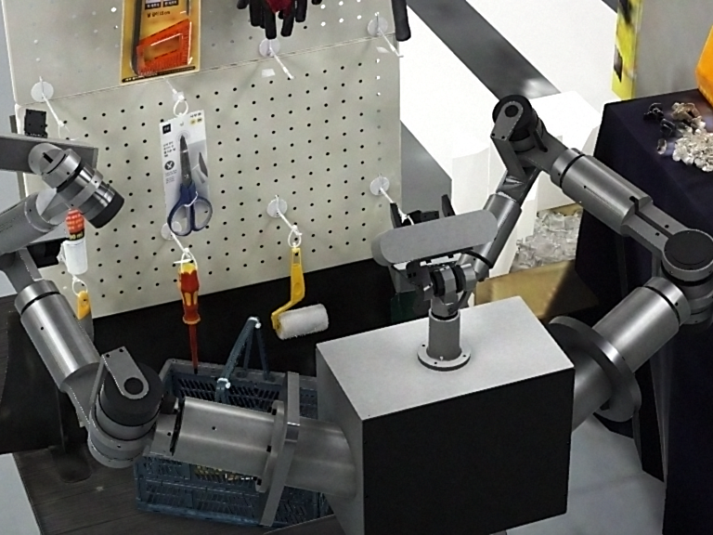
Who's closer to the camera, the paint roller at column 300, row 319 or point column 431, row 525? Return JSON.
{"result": "point column 431, row 525"}
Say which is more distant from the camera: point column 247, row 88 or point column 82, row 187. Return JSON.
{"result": "point column 247, row 88"}
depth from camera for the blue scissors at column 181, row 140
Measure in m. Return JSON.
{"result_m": 2.9}
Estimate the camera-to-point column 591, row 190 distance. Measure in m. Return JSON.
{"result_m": 2.7}
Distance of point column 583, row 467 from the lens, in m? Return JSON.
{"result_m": 4.2}
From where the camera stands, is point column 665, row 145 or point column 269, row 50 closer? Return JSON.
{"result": "point column 269, row 50"}
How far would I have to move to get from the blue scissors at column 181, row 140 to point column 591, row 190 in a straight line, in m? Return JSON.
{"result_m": 0.6}
